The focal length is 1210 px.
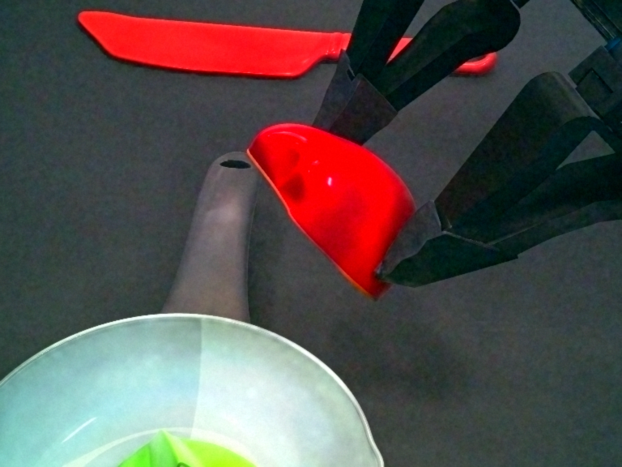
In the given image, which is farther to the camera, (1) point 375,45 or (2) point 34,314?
(2) point 34,314

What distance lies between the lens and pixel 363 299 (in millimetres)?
448

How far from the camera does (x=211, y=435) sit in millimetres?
393

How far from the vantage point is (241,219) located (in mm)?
427

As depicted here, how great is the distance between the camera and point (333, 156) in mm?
352

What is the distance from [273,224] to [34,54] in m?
0.167

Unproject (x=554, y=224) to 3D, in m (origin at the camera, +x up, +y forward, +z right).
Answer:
(0.003, 0.341, 0.068)

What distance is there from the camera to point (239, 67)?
0.560m

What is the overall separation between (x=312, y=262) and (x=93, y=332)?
0.107m

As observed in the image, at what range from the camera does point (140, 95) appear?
1.792 ft

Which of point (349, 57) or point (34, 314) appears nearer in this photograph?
point (349, 57)

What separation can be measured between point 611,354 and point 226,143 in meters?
0.187

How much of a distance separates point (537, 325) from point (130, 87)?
221 millimetres

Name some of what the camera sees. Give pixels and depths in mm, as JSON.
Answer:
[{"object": "red toy apple", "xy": [347, 231], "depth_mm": 349}]

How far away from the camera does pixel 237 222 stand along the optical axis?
16.75 inches

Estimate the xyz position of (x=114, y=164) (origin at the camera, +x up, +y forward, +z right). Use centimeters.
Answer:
(2.9, 50.7, -8.2)

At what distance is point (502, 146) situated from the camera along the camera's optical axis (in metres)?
0.322

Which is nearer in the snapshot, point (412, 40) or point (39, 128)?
point (412, 40)
